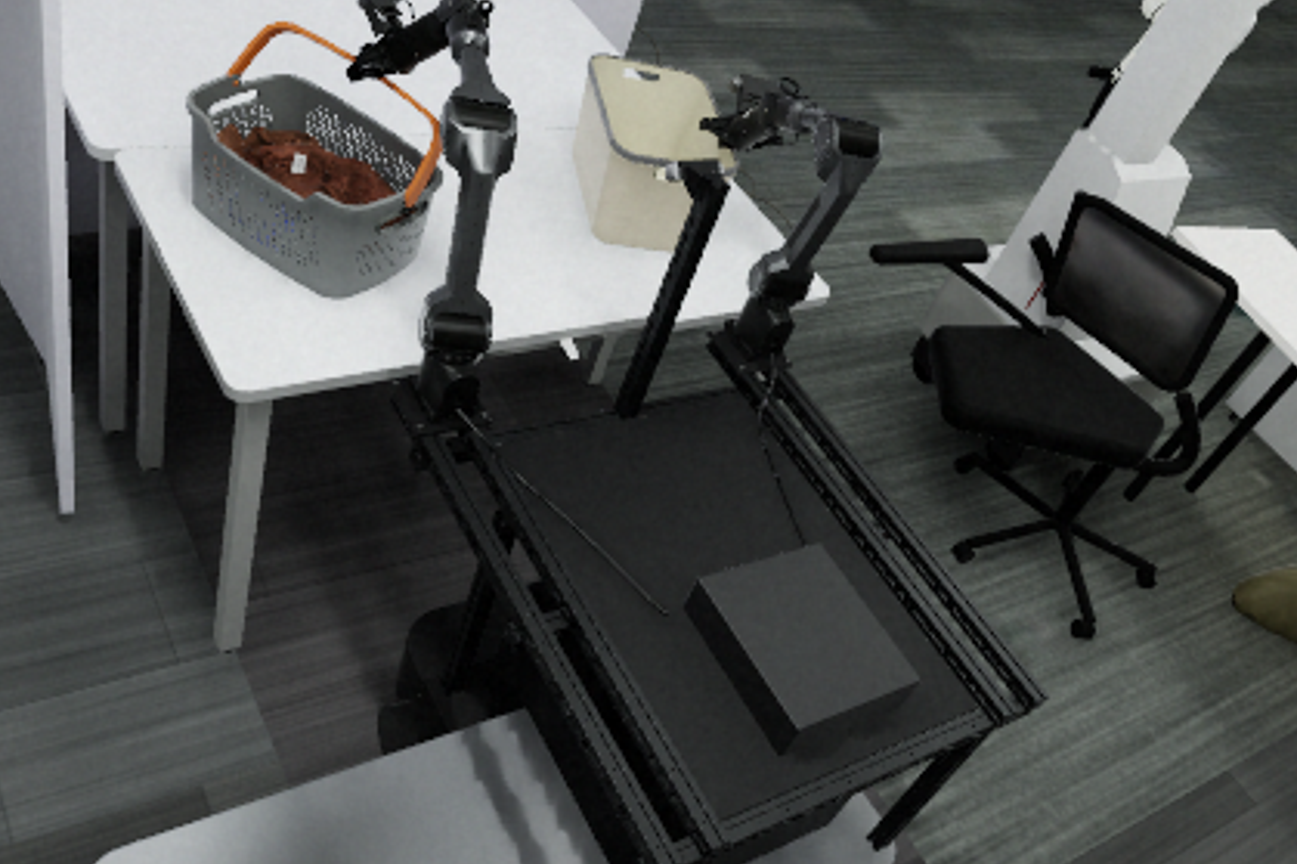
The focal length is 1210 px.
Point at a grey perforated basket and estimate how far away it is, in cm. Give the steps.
Position in the image: (363, 227)
Edge pixels: (200, 86), (423, 235)
Size in the image = sqrt((423 - 200)**2 + (235 - 86)**2) = 268 px
Real size ~ 40.8 cm
Distance from the camera = focal length * real size / size in the image = 1210 * 40.8 / 268 = 184.2 cm
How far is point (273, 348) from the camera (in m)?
1.832
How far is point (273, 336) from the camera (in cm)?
185.0
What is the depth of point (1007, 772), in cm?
270.3
